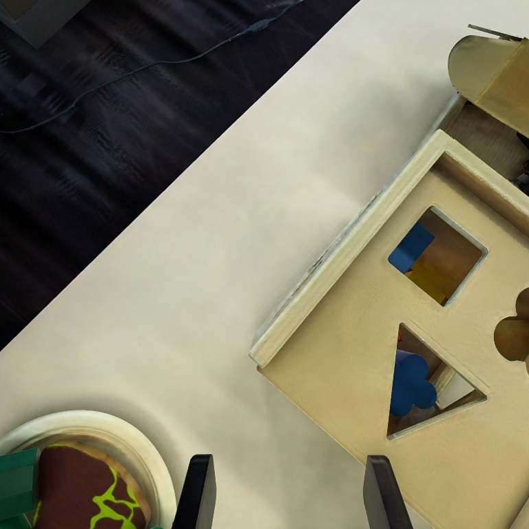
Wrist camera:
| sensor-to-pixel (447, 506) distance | 135 millimeters |
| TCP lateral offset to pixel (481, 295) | Right 91 millimeters |
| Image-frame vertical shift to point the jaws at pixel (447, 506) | Down |
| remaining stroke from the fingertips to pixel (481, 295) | 51 millimeters |
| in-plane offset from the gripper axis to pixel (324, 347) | Right 17 millimeters and up 23 millimeters |
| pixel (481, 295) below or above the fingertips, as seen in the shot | Above |
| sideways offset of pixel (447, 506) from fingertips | Right 67 millimeters |
